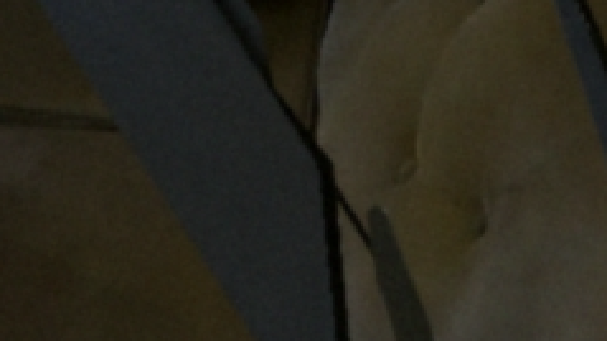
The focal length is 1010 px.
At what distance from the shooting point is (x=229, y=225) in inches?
11.77

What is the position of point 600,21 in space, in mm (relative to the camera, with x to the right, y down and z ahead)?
(163, -81, 548)

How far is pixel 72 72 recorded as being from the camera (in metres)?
0.888

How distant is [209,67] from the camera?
285 mm

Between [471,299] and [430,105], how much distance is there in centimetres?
16.2

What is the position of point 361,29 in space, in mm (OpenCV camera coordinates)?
(47, -113, 813)

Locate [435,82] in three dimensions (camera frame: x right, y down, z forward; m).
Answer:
(0.088, -0.058, 0.669)

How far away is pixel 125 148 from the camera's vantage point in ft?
2.792

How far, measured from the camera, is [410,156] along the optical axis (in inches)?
27.95

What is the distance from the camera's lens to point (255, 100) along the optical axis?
0.912ft

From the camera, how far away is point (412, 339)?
25.7 cm

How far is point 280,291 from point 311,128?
1.998 ft

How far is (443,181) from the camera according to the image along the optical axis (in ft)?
2.046

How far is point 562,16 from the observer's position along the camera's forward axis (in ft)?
0.505
